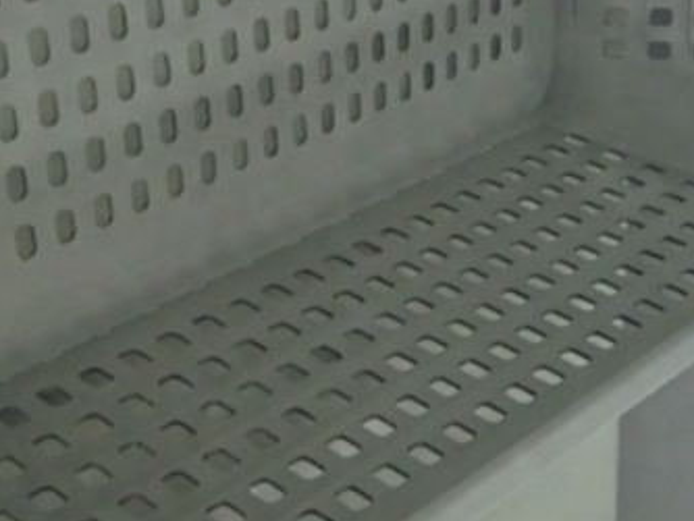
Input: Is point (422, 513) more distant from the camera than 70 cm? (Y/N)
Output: N
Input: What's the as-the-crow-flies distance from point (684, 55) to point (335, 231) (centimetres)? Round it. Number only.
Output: 13
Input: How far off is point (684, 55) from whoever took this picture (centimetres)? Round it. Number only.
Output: 48
